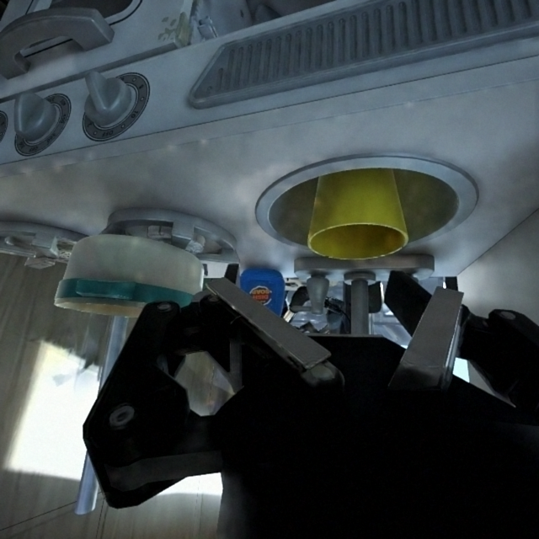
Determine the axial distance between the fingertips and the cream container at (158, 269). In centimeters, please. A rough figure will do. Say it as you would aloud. five centimetres
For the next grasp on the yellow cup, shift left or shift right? right
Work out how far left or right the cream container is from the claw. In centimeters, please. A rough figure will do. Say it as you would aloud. left: twelve centimetres
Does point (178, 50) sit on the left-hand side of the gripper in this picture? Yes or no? yes
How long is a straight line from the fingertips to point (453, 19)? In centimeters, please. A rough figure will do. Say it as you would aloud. fourteen centimetres
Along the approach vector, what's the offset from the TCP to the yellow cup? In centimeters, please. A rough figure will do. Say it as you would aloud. four centimetres
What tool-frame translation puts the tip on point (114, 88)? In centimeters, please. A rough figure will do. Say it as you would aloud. left: thirteen centimetres, up: eleven centimetres and forward: seven centimetres
